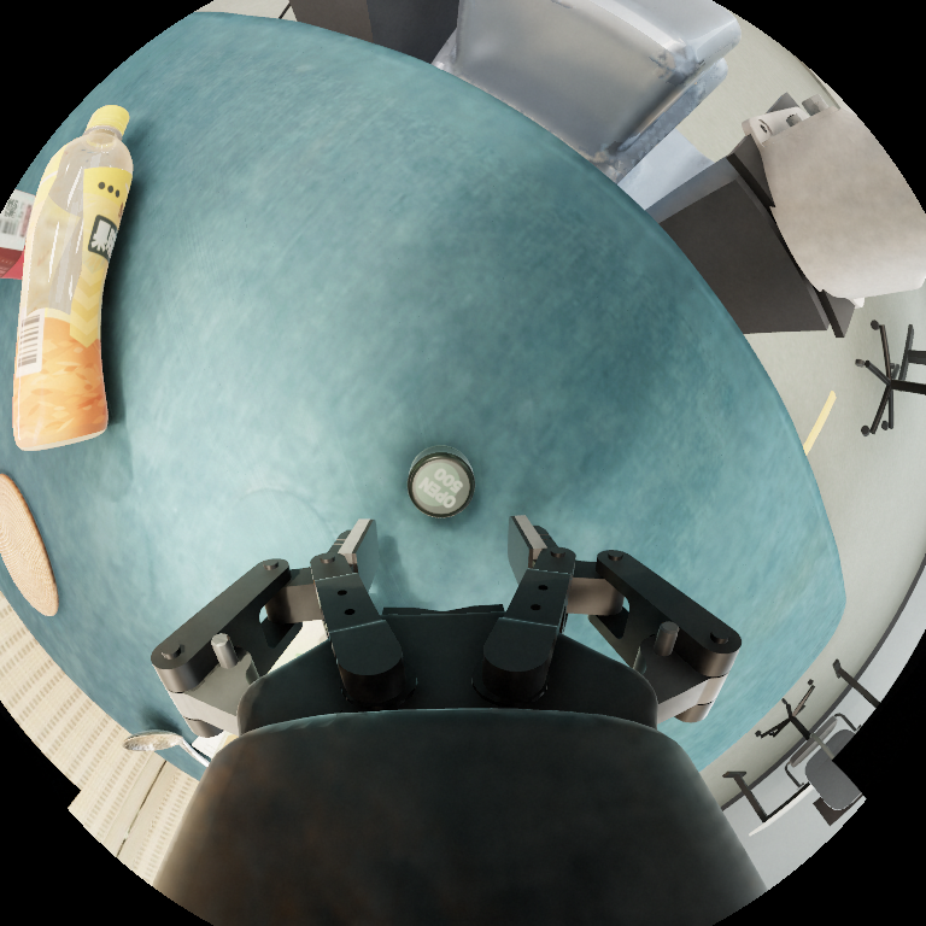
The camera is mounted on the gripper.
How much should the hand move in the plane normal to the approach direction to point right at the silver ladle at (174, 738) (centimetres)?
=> left by 29.4 cm; down by 26.3 cm
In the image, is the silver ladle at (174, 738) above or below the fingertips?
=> below
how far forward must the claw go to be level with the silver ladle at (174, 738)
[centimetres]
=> 2.2 cm
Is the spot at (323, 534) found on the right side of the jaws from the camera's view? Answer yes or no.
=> no
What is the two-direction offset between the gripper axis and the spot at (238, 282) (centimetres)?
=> left by 10.3 cm; up by 12.4 cm
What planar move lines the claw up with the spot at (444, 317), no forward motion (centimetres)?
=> right by 0.1 cm; up by 9.7 cm
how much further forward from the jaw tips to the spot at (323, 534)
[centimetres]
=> 2.3 cm
